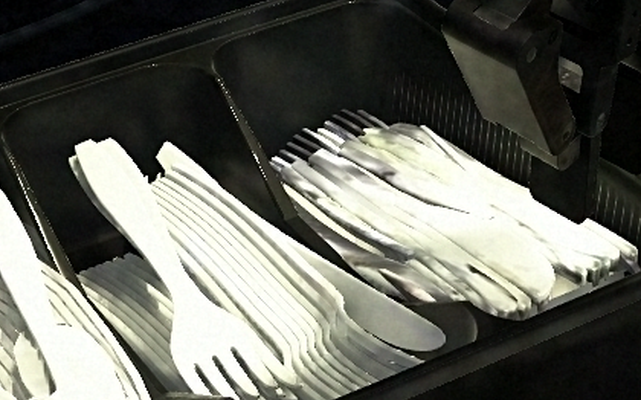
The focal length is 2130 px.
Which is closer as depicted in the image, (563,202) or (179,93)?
(563,202)

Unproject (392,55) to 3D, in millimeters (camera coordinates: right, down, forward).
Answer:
(31, -61, 898)

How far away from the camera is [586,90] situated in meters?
0.633

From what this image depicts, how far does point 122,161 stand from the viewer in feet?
2.703

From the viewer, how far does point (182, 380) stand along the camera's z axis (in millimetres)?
767

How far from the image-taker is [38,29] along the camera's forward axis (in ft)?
3.319

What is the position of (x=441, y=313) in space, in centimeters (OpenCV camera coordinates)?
(4.2, 3.9, 72.9)

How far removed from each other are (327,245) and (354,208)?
0.029 meters

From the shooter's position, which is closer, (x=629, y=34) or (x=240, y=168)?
(x=629, y=34)

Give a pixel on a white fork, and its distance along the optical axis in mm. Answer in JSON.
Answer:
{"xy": [89, 399], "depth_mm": 677}

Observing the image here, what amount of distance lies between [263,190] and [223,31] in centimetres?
7.8

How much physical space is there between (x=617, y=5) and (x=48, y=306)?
234mm

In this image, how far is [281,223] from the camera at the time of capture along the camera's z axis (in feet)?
2.710

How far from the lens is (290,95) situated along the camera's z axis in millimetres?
894

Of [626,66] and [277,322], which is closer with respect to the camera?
[626,66]

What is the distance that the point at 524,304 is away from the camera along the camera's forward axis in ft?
2.443

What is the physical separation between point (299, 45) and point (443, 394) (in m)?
0.241

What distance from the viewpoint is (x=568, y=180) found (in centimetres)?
66.6
